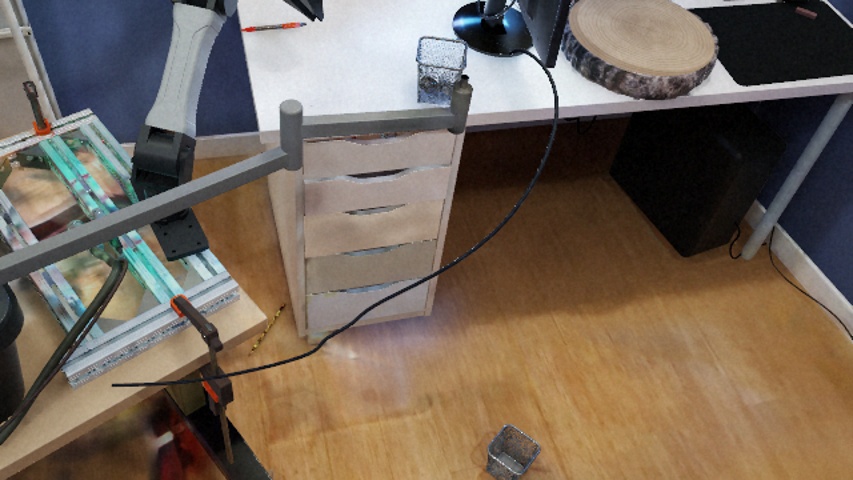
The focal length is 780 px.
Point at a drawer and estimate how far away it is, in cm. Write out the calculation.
Pixel: (329, 226)
Edge pixels: (303, 236), (439, 221)
Size in the image = √((439 - 303)² + (236 - 221)²) = 137 px
Real size ≈ 32.1 cm
Distance from the camera = focal length × real size / size in the image = 780 × 32.1 / 137 = 182.8 cm
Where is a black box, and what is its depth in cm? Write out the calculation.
Pixel: (657, 158)
Edge pixels: (626, 126), (752, 204)
Size in the image = √((752 - 626)² + (204 - 126)²) = 148 px
Real size ≈ 44.5 cm
Distance from the camera = focal length × real size / size in the image = 780 × 44.5 / 148 = 234.5 cm
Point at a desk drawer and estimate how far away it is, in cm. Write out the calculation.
Pixel: (317, 190)
Edge pixels: (304, 198), (449, 181)
Size in the image = √((449 - 304)² + (198 - 181)²) = 146 px
Real size ≈ 32.3 cm
Distance from the camera = focal length × real size / size in the image = 780 × 32.3 / 146 = 172.6 cm
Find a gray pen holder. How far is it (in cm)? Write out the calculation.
Pixel: (429, 98)
Edge pixels: (435, 106), (444, 37)
Size in the image = √((444 - 435)² + (106 - 37)²) = 70 px
Real size ≈ 13.8 cm
Distance from the camera = focal length × real size / size in the image = 780 × 13.8 / 70 = 153.8 cm
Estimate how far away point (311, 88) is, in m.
1.581
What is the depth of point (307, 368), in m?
1.992
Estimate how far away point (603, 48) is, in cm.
169.2
